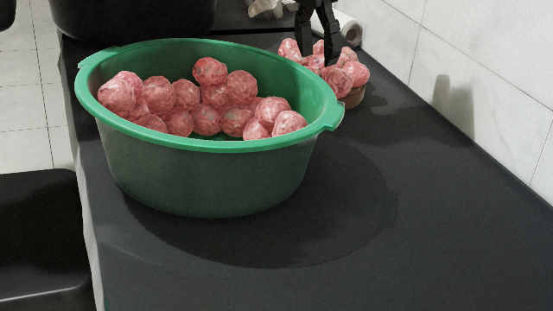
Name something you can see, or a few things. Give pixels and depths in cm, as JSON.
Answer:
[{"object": "meatball", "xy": [205, 76], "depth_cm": 118.7}]

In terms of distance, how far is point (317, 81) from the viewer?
113.4 cm

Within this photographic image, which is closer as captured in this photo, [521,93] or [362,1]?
[521,93]

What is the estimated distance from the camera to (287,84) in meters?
1.205

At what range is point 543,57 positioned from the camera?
43.55 inches

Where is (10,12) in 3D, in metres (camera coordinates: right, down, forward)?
(-0.562, -0.302, 1.305)

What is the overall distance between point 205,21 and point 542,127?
91.8 centimetres

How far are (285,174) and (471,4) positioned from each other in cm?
59.1

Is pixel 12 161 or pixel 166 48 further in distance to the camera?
pixel 12 161

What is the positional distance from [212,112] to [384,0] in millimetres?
653

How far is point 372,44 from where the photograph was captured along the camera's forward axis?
168.6 centimetres

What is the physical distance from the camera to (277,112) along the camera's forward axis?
115.6 cm

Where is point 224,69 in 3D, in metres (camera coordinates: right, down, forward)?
(-0.102, -0.168, 1.203)

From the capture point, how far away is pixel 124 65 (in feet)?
3.756

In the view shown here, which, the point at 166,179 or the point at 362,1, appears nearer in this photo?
the point at 166,179

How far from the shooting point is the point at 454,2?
133.4cm

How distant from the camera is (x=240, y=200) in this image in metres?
0.978

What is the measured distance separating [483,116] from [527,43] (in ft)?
0.622
